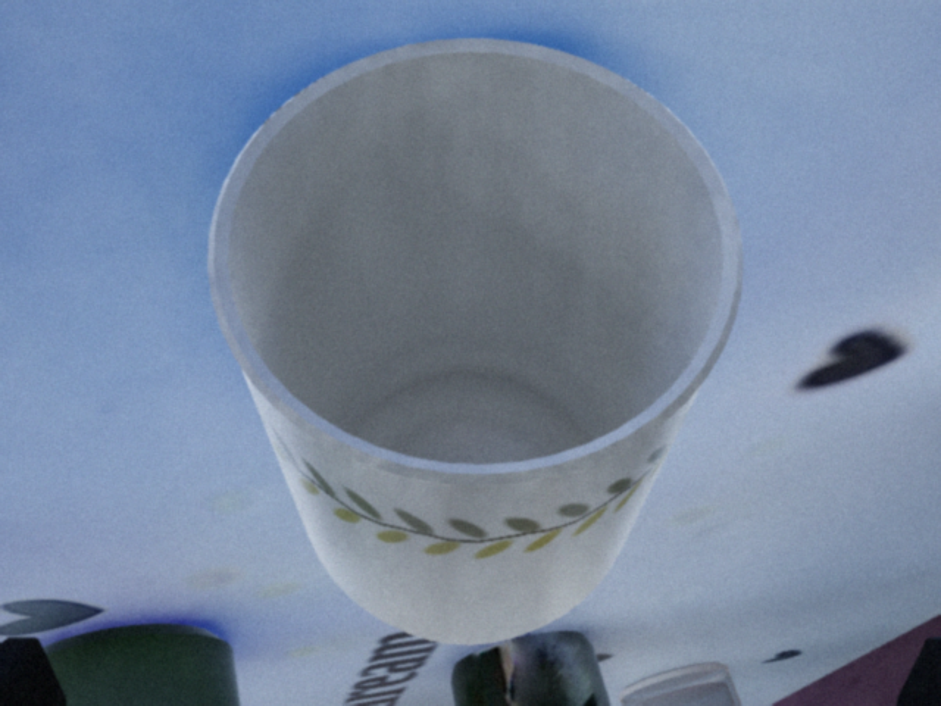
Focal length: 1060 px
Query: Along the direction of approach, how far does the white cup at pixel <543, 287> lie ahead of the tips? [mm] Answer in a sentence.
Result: The approach depth from the fingertips to the white cup at pixel <543, 287> is about 84 millimetres.
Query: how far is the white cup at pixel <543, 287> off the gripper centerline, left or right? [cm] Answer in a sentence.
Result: Measured sideways from the fingers, the position of the white cup at pixel <543, 287> is 1.2 centimetres right.
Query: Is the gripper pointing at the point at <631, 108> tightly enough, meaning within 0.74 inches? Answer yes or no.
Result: no
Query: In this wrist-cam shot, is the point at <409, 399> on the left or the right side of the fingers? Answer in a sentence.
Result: Aligning the TCP with the point at <409, 399> requires a shift to the left.
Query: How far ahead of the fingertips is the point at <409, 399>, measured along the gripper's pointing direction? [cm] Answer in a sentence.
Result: The along-axis distance from the fingertips to the point at <409, 399> works out to 9.1 centimetres.
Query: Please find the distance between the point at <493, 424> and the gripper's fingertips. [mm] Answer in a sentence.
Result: Right now, the point at <493, 424> is 103 millimetres from the gripper tips.
